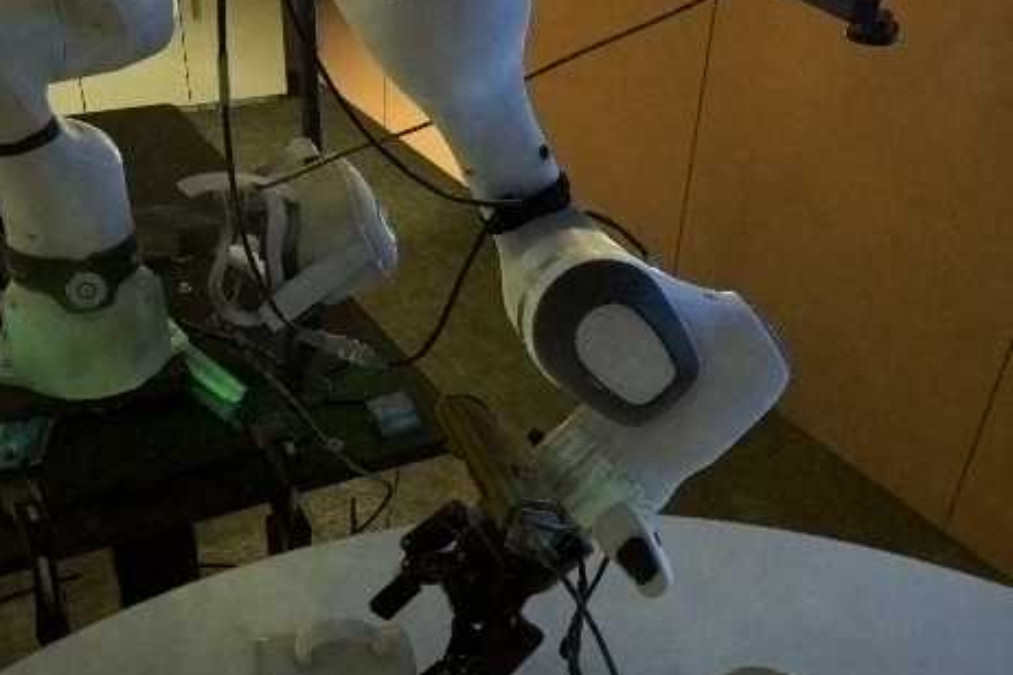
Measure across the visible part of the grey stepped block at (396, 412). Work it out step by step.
Physical size ≈ 4.5 cm
Edge pixels: (370, 421), (413, 407)
Apparent size = √((413 − 370)² + (421 − 407)²) = 45 px
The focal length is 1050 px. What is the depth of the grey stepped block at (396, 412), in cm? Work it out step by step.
Distance = focal length × physical size / apparent size = 1050 × 4.5 / 45 = 105.0 cm
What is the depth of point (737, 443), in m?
2.345
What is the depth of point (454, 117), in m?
0.682
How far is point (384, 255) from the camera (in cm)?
96.9
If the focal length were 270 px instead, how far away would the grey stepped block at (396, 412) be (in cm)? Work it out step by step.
Distance = focal length × physical size / apparent size = 270 × 4.5 / 45 = 27.0 cm
